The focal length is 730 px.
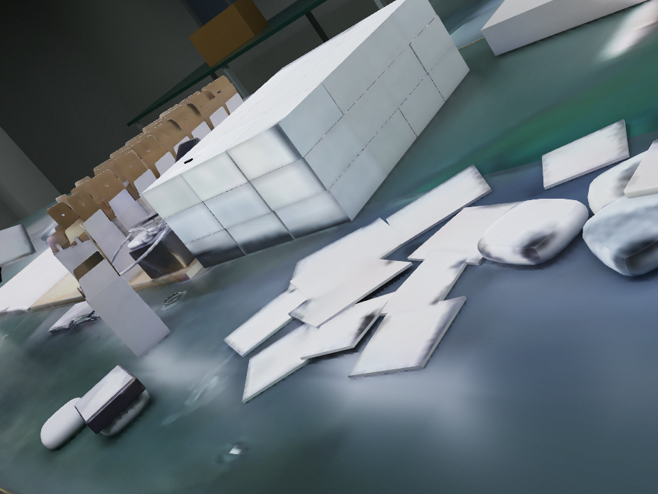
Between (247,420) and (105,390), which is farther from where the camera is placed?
(105,390)

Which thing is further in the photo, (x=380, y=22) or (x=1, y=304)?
(x=1, y=304)

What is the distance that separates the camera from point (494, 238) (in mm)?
603

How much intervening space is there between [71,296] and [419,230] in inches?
42.14

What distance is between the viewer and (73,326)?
4.608 ft

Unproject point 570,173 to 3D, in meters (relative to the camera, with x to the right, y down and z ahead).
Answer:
(0.216, -0.066, 0.653)

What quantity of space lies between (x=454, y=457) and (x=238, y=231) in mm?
659

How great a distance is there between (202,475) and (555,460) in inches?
13.23

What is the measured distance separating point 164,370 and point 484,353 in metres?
0.496

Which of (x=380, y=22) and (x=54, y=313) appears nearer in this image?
(x=380, y=22)

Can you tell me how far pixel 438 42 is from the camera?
1.117m

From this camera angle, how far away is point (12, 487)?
890mm

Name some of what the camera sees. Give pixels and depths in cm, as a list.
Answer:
- stacked white boxes (400, 73): 104.2 cm
- white box (225, 174): 98.1 cm

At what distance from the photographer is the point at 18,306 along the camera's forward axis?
1976 millimetres

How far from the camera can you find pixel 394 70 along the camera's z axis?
1.035 metres

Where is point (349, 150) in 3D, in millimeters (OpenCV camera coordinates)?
(26, -124, 940)

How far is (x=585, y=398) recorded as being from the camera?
1.374 feet

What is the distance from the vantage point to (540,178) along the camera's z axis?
2.266ft
